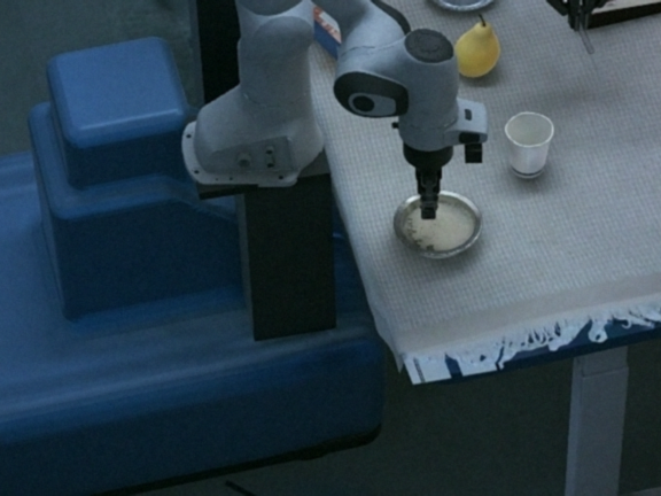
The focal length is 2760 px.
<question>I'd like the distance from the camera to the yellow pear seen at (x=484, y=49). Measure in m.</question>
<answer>Roughly 4.44 m.</answer>
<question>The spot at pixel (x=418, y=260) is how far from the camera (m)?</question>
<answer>Roughly 4.24 m from the viewpoint.</answer>
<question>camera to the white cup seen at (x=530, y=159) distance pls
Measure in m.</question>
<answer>4.30 m, roughly.</answer>
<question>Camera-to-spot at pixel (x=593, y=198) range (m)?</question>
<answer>4.31 m or so.</answer>
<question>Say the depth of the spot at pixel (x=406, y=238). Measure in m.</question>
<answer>It's about 4.21 m away.</answer>
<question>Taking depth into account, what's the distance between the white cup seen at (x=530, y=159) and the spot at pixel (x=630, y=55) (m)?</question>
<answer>The distance is about 0.33 m.</answer>
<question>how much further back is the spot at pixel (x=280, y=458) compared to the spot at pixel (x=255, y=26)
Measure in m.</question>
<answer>My estimate is 0.74 m.</answer>
